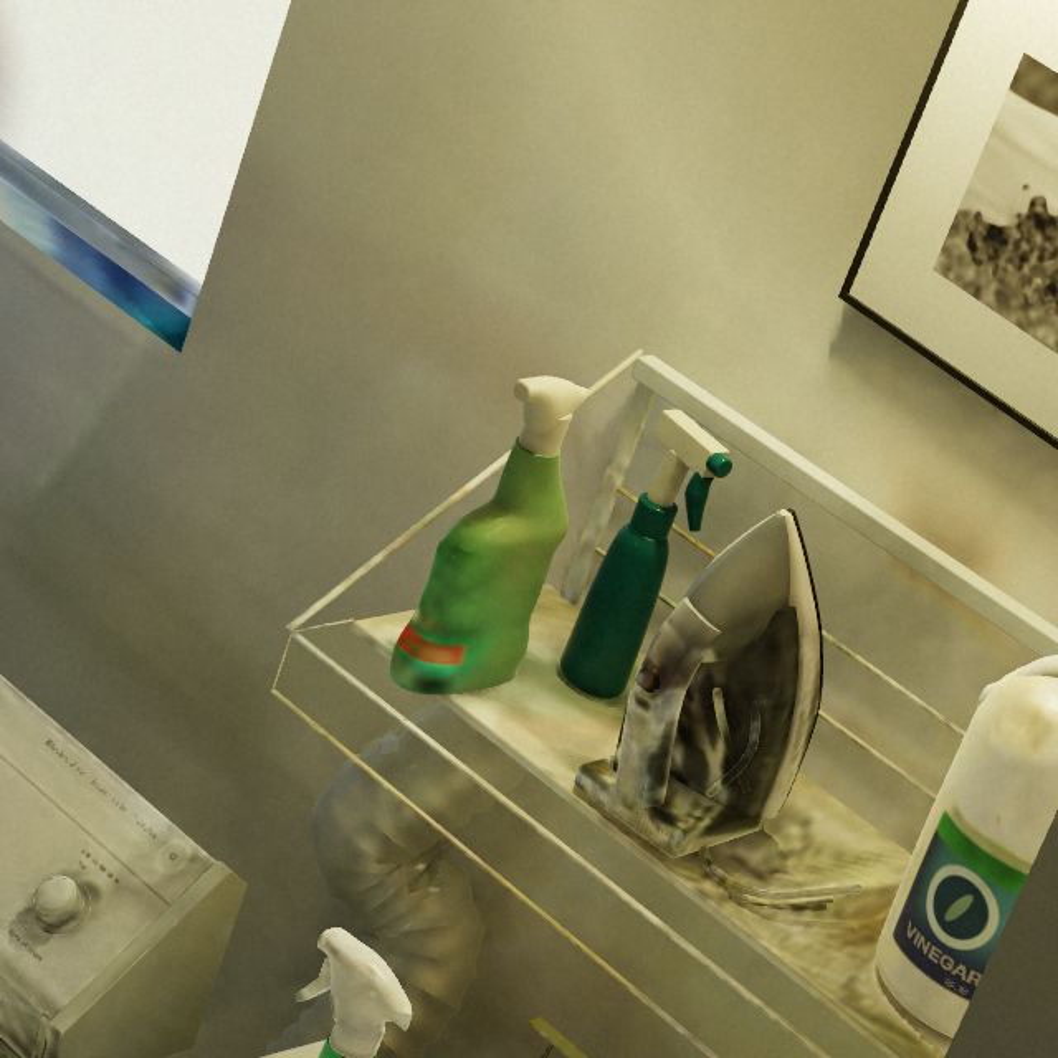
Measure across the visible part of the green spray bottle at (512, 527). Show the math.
True size: about 24.7 cm
Opposite edges: (440, 694), (575, 384)
Size in pixels = sqrt((575 - 440)^2 + (694 - 384)^2) = 338 px
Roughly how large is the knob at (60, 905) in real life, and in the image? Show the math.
True size: about 4.1 cm
Opposite edges: (60, 876), (60, 931)
Size in pixels = 931 - 876 = 55 px
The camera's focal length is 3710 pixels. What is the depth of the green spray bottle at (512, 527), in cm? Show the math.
Depth = focal length * true size / size in pixels = 3710 * 24.7 / 338 = 271.1 cm
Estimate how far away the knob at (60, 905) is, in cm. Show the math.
Depth = focal length * true size / size in pixels = 3710 * 4.1 / 55 = 276.6 cm
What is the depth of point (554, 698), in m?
2.72
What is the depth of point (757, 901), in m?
2.54
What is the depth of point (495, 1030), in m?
2.97
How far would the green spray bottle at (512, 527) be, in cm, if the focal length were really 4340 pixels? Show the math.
Depth = focal length * true size / size in pixels = 4340 * 24.7 / 338 = 317.2 cm
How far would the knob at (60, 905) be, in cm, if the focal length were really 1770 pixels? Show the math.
Depth = focal length * true size / size in pixels = 1770 * 4.1 / 55 = 131.9 cm
